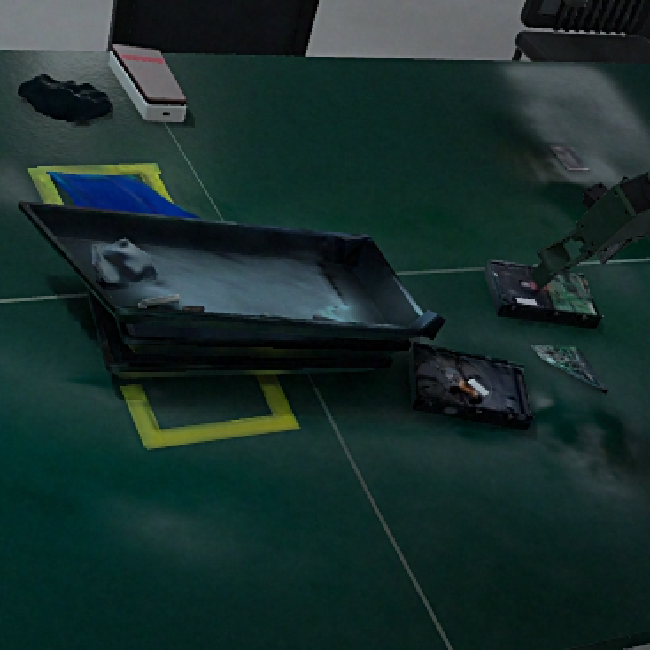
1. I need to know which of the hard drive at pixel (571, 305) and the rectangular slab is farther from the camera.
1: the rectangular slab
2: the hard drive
1
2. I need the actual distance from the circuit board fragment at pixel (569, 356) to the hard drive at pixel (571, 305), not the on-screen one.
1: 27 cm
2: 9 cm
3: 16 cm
2
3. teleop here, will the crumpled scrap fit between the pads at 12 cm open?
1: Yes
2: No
1
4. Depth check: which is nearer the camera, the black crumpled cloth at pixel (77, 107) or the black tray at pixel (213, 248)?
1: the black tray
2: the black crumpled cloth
1
